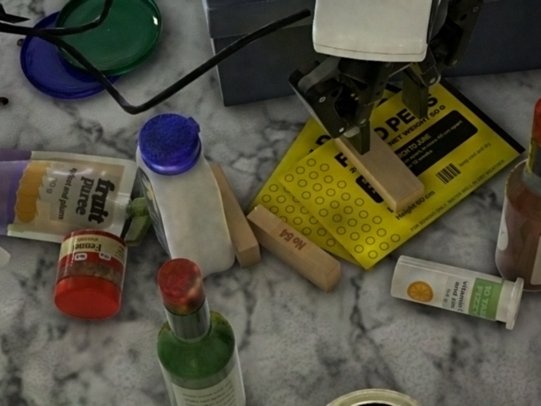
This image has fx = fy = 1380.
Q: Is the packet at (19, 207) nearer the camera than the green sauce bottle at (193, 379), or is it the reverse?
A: the green sauce bottle
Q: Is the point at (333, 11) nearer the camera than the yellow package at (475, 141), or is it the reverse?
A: the point at (333, 11)
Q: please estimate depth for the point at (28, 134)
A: 1.057 meters
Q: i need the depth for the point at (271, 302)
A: 0.967 meters
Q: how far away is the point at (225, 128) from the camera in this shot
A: 1.049 meters
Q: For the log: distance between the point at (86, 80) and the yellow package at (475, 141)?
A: 0.304 meters
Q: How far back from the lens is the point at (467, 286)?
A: 0.928 meters
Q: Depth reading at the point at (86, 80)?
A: 1.077 meters
